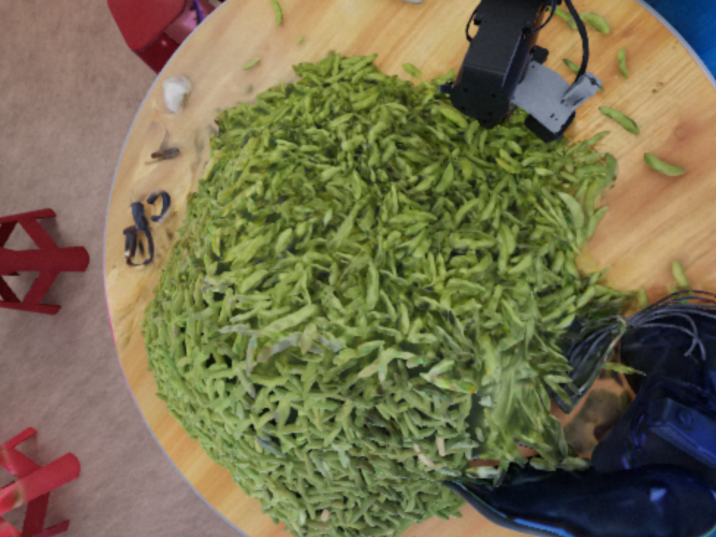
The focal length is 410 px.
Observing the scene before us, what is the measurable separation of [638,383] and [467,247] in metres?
0.318

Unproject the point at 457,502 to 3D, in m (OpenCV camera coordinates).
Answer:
(0.156, 0.376, 0.679)

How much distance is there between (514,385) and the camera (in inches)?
22.98

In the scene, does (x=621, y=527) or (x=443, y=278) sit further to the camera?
(x=621, y=527)

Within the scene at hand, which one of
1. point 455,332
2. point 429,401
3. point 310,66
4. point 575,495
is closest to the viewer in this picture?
point 455,332

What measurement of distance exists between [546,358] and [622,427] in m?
0.144

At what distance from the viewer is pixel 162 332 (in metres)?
0.651

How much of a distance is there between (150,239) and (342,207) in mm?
527

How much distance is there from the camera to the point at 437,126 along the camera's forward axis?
61.0 centimetres

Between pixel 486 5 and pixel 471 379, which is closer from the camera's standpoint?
pixel 486 5

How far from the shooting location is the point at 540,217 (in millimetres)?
616

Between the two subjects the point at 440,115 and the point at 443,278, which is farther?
the point at 440,115

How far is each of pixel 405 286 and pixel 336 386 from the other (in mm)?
154

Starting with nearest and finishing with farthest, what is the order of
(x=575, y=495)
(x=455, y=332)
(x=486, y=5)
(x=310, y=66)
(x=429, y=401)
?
1. (x=486, y=5)
2. (x=455, y=332)
3. (x=429, y=401)
4. (x=575, y=495)
5. (x=310, y=66)

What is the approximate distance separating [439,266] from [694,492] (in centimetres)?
42.1

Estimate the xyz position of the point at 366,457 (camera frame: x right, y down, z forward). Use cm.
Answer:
(0.9, 26.7, 58.8)

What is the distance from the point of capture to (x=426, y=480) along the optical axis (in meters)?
0.631

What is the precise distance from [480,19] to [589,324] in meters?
0.447

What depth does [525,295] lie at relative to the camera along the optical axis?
1.798ft

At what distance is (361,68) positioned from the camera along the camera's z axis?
69.6cm

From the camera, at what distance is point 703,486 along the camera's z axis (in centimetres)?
54.5

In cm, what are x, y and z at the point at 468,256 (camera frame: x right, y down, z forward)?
(14.1, -1.6, 53.8)

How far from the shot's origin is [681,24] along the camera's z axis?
2.334 feet
